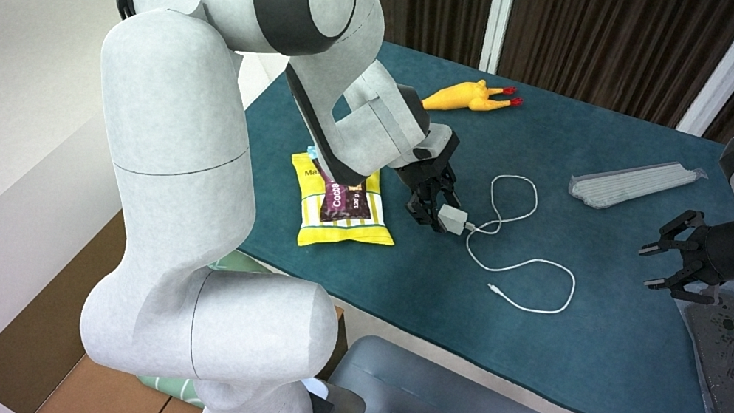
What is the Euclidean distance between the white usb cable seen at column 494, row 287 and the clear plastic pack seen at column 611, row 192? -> 329 mm
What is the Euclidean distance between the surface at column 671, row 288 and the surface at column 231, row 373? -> 631 mm
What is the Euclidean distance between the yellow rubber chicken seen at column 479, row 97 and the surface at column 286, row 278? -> 821 mm
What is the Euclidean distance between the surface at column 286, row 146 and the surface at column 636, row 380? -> 811 mm
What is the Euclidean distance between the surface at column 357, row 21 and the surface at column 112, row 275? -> 351 mm
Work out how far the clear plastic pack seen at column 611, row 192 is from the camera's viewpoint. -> 1035 mm
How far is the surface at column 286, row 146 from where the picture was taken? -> 1162 mm
